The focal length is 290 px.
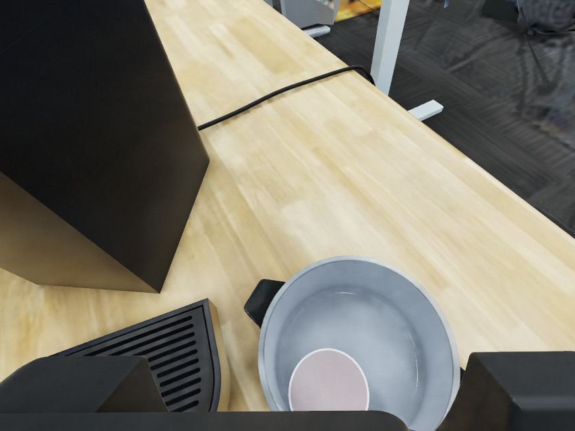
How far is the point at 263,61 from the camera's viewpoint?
0.50m

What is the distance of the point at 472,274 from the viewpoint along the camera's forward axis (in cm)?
26.1

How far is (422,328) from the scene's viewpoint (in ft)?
0.70

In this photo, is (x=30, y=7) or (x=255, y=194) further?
(x=255, y=194)

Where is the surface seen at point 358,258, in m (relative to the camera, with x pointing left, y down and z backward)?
(-0.054, 0.032, -0.215)

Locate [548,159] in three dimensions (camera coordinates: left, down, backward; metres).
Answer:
(-1.219, -0.263, -1.269)

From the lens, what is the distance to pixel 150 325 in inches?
9.19

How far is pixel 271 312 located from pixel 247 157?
0.23 meters

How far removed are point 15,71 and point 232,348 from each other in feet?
0.72

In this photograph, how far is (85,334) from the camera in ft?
0.87

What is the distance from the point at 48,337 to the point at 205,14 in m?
0.63

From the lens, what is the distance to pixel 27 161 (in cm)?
15.4

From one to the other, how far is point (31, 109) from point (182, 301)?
180 millimetres

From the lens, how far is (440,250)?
0.910 ft

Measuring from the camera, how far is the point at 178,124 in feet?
0.96

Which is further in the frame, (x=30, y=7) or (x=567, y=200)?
(x=567, y=200)

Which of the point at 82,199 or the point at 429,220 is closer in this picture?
the point at 82,199

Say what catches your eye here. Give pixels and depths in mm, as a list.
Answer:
- black cable (331, 74): 455 mm
